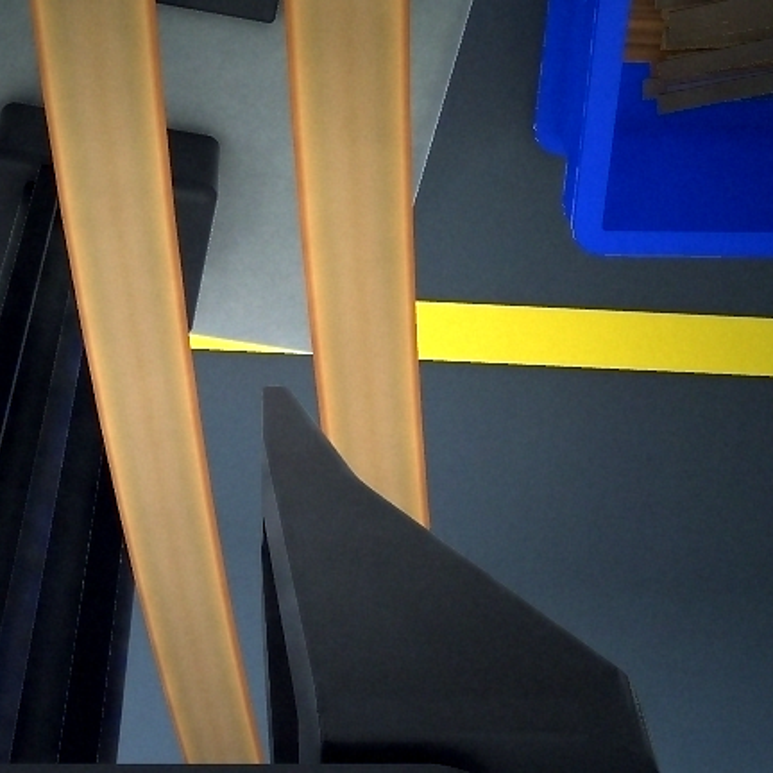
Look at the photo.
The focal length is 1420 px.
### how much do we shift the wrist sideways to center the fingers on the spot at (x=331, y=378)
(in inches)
Right by 1.1 in.

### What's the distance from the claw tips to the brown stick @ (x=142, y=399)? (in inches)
Approximately 3.6 in.

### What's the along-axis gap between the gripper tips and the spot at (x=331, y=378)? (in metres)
Approximately 0.075 m.

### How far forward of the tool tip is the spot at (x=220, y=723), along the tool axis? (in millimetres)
Approximately 84 mm.

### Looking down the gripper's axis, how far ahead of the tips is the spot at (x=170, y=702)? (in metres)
Approximately 0.083 m.

